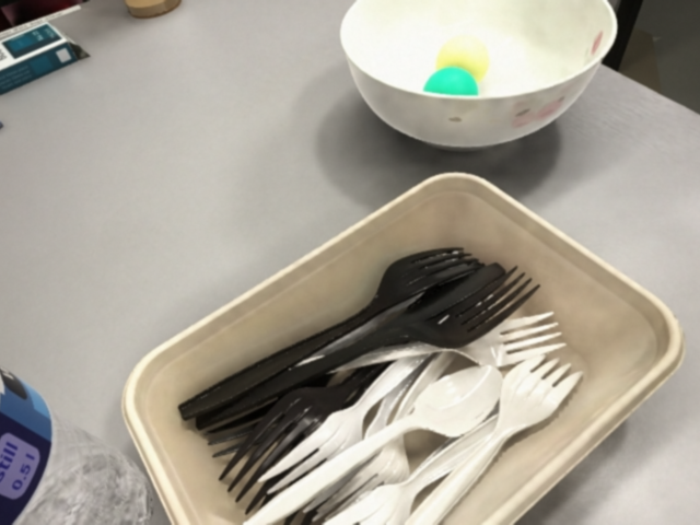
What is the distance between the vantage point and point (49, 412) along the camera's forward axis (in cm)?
16.8

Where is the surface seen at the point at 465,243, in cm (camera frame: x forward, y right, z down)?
(30.7, 6.8, -1.1)

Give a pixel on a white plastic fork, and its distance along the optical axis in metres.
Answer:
[515, 410], 0.242 metres

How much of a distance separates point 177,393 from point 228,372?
27 millimetres

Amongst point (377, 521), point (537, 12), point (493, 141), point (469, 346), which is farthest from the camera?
point (537, 12)

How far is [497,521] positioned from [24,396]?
0.16 meters

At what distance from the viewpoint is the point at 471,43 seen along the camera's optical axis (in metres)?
0.38

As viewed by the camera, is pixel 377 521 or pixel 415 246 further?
pixel 415 246

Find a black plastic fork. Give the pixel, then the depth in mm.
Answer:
(396,277), 279 mm

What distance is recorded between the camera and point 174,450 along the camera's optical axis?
22.4 cm

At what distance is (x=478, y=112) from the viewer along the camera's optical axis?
30.5cm

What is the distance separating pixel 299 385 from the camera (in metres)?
0.25

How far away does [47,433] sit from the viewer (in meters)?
0.16

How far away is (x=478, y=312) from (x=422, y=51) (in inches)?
10.00

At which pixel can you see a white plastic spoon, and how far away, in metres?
(465, 395), 0.264 metres

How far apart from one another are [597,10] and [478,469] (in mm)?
306

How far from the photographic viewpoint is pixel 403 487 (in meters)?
0.23

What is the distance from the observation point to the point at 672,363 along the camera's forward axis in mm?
216

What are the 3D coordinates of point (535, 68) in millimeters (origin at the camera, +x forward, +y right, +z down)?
(400, 141, -148)

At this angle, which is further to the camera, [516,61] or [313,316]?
[516,61]
